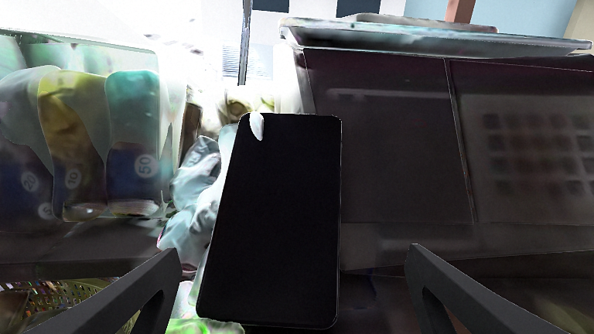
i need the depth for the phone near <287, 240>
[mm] 161 millimetres or so.
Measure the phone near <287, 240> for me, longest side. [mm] It's about 138 millimetres long.
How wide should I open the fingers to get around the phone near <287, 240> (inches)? I'd estimate 3.1 inches.
